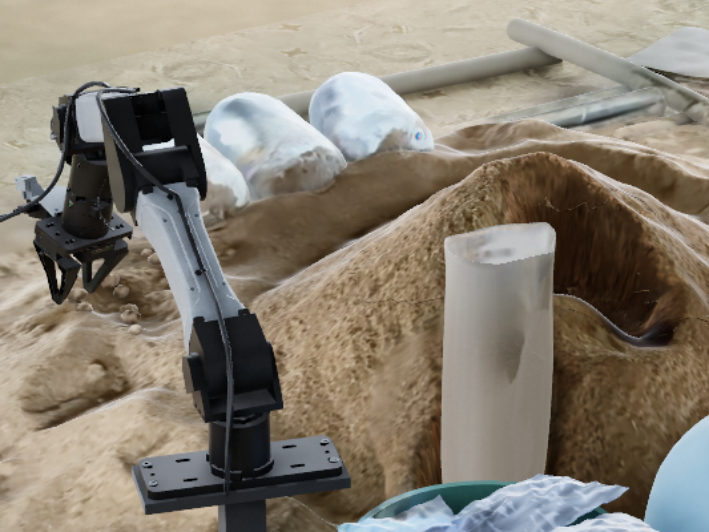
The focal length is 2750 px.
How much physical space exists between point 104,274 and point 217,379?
0.580 m

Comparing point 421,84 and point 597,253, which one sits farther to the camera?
point 421,84

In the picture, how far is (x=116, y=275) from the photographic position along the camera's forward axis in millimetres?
3377

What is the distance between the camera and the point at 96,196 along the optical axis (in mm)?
3169

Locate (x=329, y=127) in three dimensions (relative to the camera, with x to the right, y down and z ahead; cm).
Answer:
(-3.4, -18.6, 367.0)

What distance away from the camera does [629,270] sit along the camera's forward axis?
316.9cm

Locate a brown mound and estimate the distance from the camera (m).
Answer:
[536,176], 3.196 m

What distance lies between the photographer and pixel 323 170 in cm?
353.6

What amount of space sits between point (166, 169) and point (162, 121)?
71 millimetres

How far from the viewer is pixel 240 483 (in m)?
2.748

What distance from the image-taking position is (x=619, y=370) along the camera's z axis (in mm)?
2966

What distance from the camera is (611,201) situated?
3.181 metres

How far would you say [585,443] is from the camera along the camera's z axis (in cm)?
292.5

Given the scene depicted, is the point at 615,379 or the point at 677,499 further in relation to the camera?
the point at 615,379

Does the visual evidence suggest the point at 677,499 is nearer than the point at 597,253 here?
Yes

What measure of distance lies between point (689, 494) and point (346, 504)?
1.705ft

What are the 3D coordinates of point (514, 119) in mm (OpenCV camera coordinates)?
(228, -210, 3926)

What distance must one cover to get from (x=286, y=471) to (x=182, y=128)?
1.299 feet
